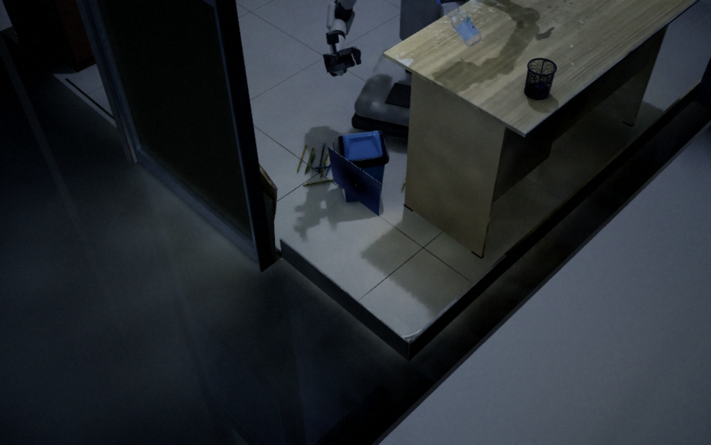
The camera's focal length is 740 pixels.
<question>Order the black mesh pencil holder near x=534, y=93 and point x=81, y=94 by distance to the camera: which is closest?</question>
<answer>the black mesh pencil holder near x=534, y=93</answer>
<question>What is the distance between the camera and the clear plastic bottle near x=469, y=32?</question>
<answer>2.40 m</answer>
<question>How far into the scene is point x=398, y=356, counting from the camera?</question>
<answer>2.57 m</answer>
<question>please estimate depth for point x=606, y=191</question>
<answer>3.10 m</answer>
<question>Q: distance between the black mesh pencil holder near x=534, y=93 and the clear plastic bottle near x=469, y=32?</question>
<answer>0.29 m</answer>
